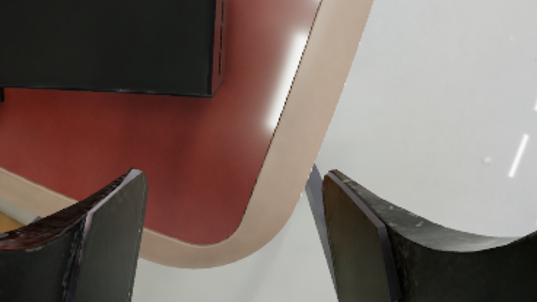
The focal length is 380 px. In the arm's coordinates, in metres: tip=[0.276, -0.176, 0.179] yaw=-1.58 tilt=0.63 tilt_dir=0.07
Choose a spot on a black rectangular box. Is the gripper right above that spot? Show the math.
Black rectangular box: pixel (114, 25)
Spot straight below the gripper: (246, 94)
Offset right in the picture ~ -0.083 m
Offset up in the picture ~ 0.058 m
Picture right, in the arm's axes = (cos(yaw), sin(yaw)) = (cos(-1.58), sin(-1.58)) = (-0.009, -1.000)
Picture up, in the arm's axes = (-sin(yaw), cos(yaw)) = (1.000, -0.009)
Move = offset right * picture right + offset up * picture up = -0.083 * (-0.009, -1.000) + 0.058 * (1.000, -0.009) = (0.059, 0.082) m
Goal = tip + move = (0.276, -0.176) + (0.059, 0.082) = (0.335, -0.094) m
Distance to move = sqrt(0.059**2 + 0.082**2) = 0.101 m
Lined up (within 0.02 m)? 0.101 >= 0.02, so no
